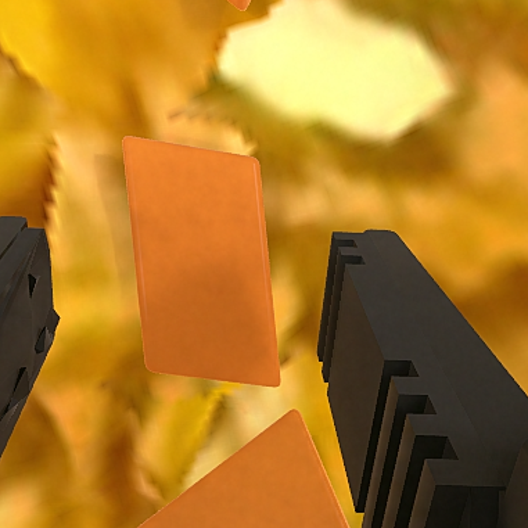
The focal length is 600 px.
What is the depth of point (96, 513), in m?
0.095
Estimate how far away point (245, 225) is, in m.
0.087
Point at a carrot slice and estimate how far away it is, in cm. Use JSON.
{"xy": [200, 323], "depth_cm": 8.7}
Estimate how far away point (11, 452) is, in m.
0.097
